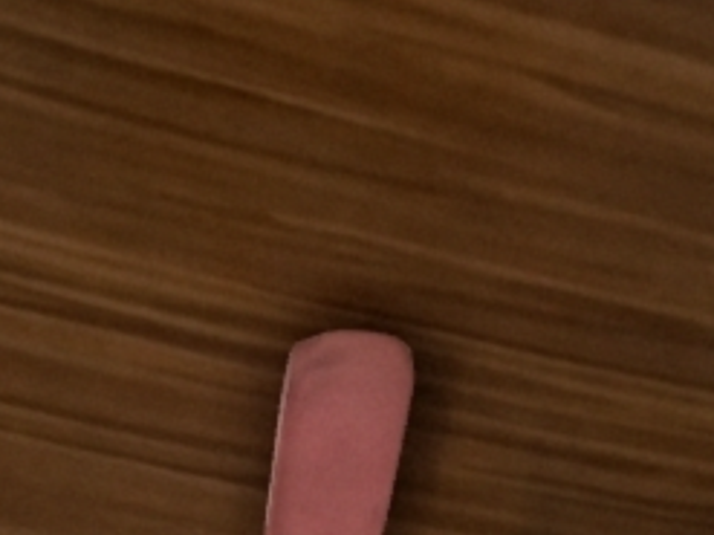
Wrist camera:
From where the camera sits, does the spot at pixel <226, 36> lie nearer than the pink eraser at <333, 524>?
Yes.
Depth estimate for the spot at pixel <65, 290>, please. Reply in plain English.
I'd say 172 millimeters.
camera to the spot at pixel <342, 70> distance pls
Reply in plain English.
The camera is 156 millimeters from the spot at pixel <342, 70>.
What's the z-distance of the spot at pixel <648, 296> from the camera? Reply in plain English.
The depth is 179 millimeters.
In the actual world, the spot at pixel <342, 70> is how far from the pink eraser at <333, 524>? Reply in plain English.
Estimated: 80 millimeters.
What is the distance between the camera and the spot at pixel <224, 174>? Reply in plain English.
Its depth is about 163 millimeters.
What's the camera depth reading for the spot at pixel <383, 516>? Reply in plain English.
It's roughly 186 millimeters from the lens.
